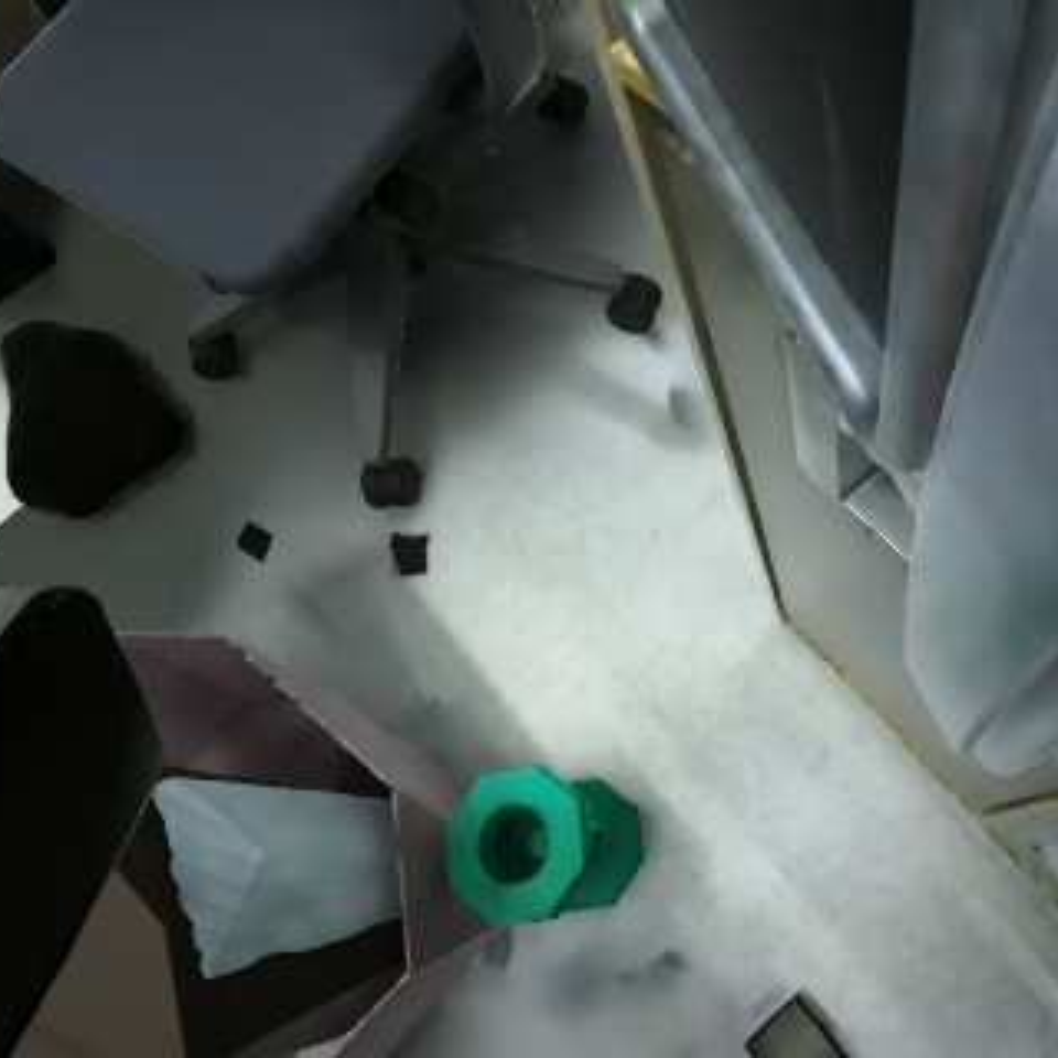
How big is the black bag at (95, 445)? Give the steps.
Physical span ≈ 27.6 cm
Endpoints: (89, 327), (99, 512)
Apparent span = sqrt((99 - 89)^2 + (512 - 327)^2) = 185 px
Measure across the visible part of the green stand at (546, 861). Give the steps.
Physical span ≈ 12.1 cm
Endpoints: (533, 767), (554, 918)
Apparent span = sqrt((554 - 533)^2 + (918 - 767)^2) = 152 px
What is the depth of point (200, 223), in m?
0.74
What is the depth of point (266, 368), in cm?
123.8
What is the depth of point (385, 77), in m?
0.76
